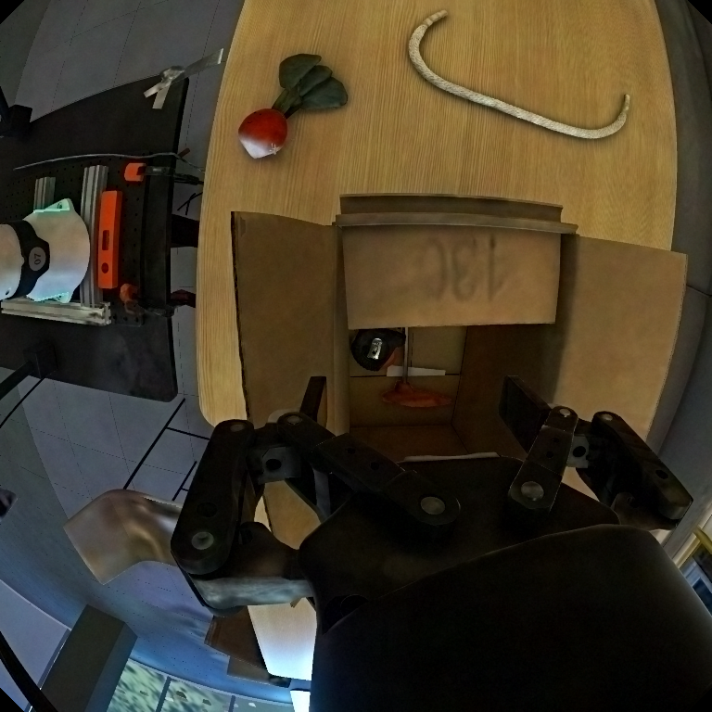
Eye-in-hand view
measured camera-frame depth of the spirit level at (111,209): 0.405 m
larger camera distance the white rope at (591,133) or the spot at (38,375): the spot at (38,375)
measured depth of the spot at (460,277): 0.261 m
